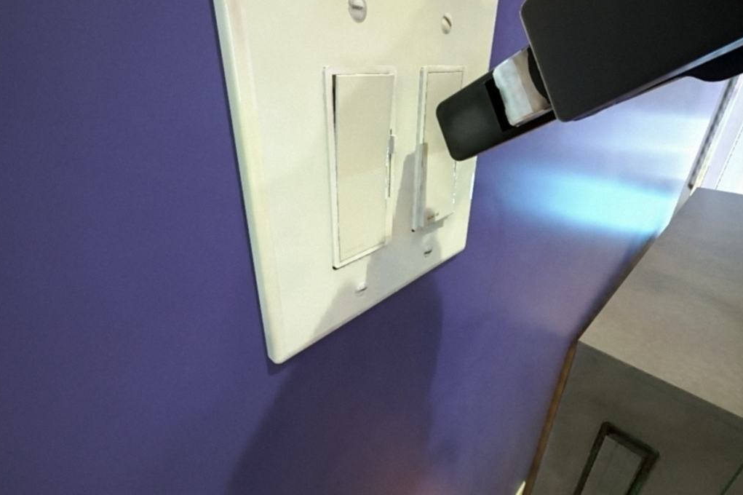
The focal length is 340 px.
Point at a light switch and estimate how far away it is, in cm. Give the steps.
Location: (364, 136)
Edge pixels: (362, 252), (365, 74)
Size in the image = √((365 − 362)² + (252 − 74)²) = 178 px
Physical size ≈ 6.2 cm
Depth = focal length × physical size ÷ size in the image = 340 × 6.2 ÷ 178 = 11.8 cm
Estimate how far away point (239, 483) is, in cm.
13.4
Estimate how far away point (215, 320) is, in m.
0.105
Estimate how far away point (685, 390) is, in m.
0.496
